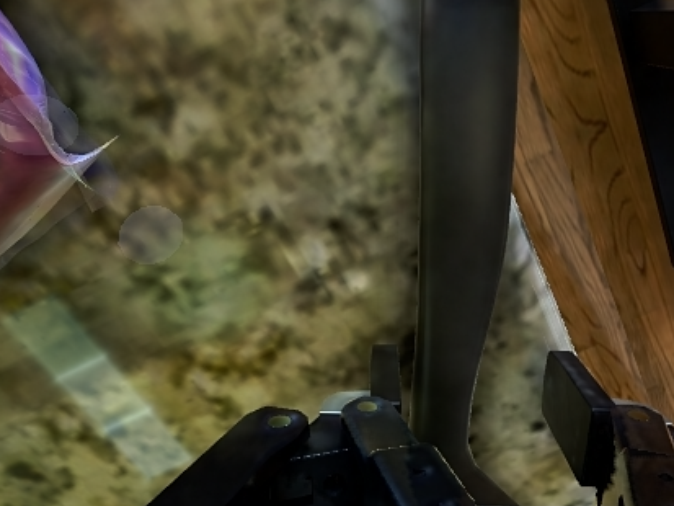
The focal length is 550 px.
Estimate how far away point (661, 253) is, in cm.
118.2
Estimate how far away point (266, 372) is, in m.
0.170
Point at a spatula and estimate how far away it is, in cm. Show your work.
Pixel: (459, 188)
Edges: (419, 189), (512, 190)
Apparent size = sqrt((512 - 419)^2 + (190 - 189)^2) = 93 px
True size ≈ 2.3 cm
Distance from the camera = focal length * true size / apparent size = 550 * 2.3 / 93 = 13.6 cm
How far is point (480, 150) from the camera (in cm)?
13.2
